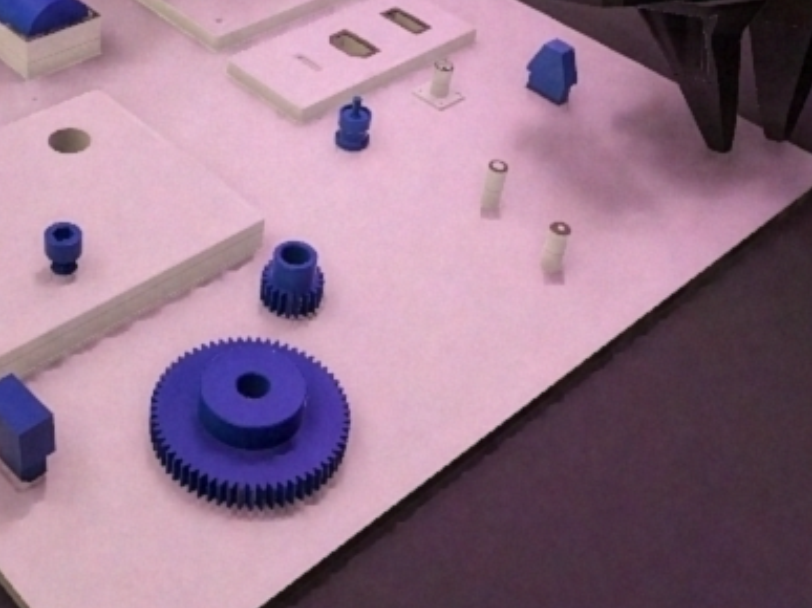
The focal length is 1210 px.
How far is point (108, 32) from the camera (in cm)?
56.9
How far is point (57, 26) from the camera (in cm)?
53.2
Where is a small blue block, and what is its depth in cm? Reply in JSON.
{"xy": [552, 84], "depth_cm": 54.3}
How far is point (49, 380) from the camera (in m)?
0.394
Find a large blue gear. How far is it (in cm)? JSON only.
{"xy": [223, 409], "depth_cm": 36.3}
